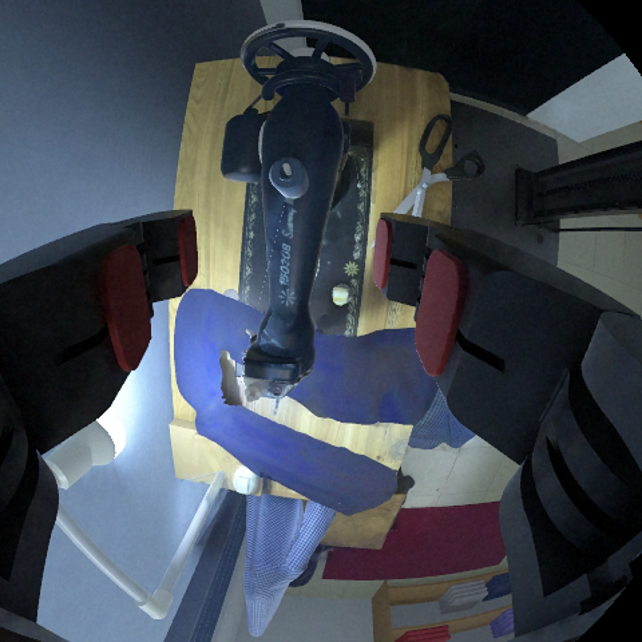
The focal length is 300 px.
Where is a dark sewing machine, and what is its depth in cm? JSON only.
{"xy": [285, 272], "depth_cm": 26.1}
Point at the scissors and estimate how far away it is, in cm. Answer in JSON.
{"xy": [424, 183], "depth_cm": 36.0}
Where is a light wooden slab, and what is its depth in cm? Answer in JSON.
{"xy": [191, 458], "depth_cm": 49.8}
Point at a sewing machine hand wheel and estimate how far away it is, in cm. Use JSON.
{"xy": [284, 30], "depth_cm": 17.1}
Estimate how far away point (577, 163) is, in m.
0.39
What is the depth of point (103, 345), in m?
0.06
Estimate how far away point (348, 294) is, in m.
0.42
